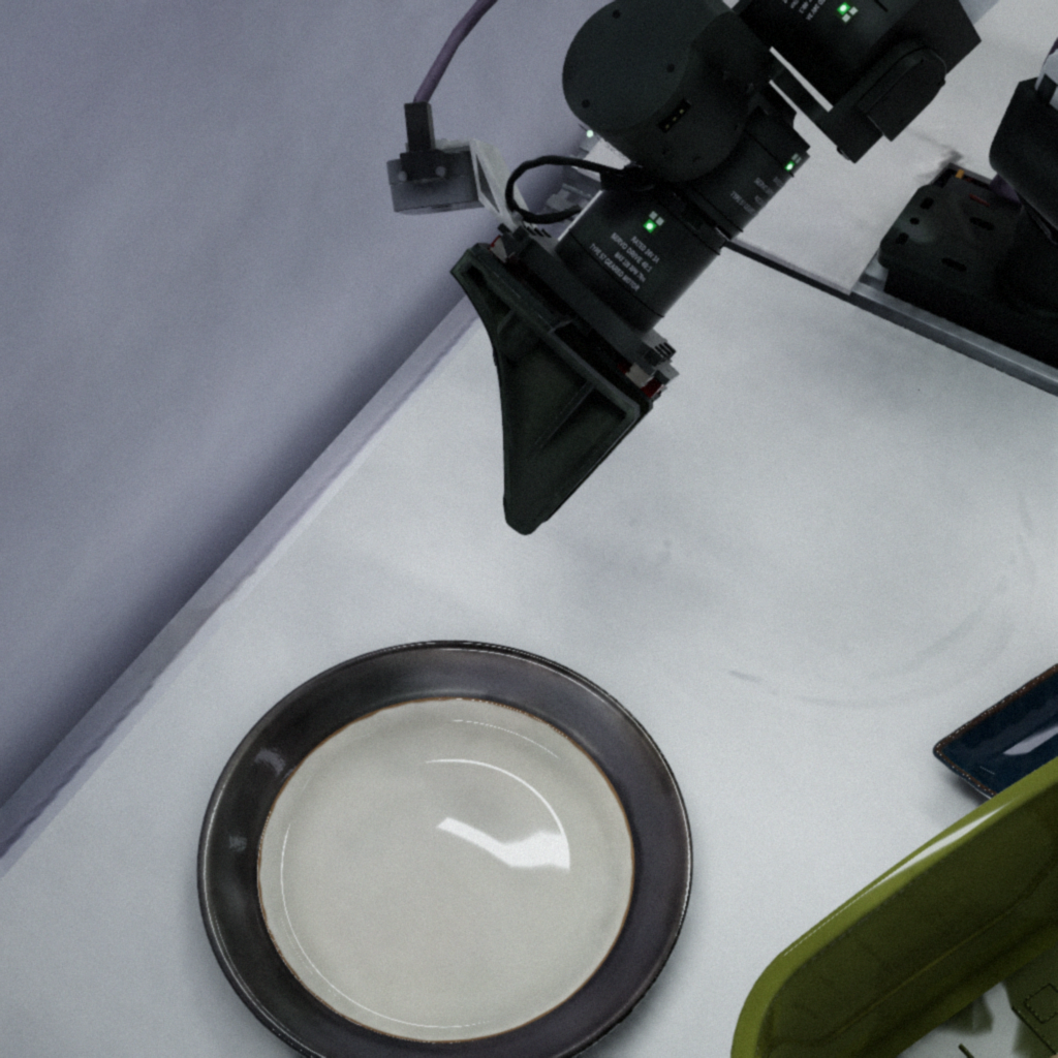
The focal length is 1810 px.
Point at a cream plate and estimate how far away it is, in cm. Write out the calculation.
Location: (416, 785)
Endpoints: (197, 848), (693, 848)
Size in pixels = 693 − 197 = 496 px
Real size ≈ 22.9 cm
Depth = focal length × real size ÷ size in pixels = 1810 × 22.9 ÷ 496 = 83.6 cm
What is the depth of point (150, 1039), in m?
0.813
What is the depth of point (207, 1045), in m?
0.813
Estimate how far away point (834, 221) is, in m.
1.118
